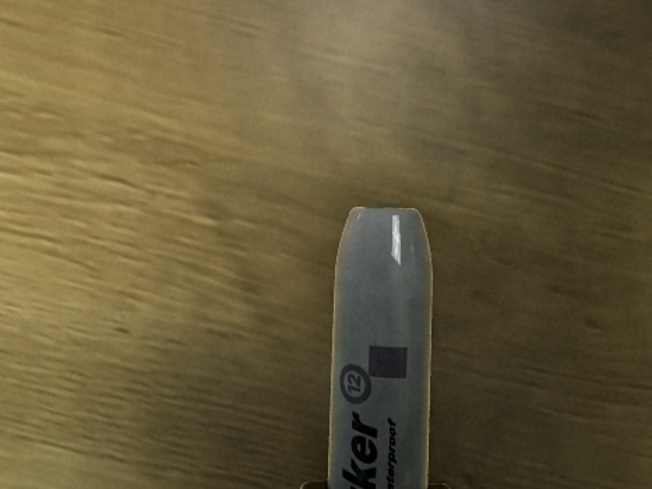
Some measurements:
> Distance of the point at [165, 352] from the lens (metres)?
0.172
> what is distance of the point at [222, 148] to the camera
[metres]
0.162
> The point at [284, 261] further away than the point at [348, 246]? (yes/no)
Yes
> What's the distance from my viewpoint to the marker @ [388, 380] (metres)?
0.101
> The point at [335, 384] and the point at [305, 18]: which is further from the camera?
point at [305, 18]
> What's the distance between the marker @ [388, 380] and the point at [335, 384] (metres)?
0.012
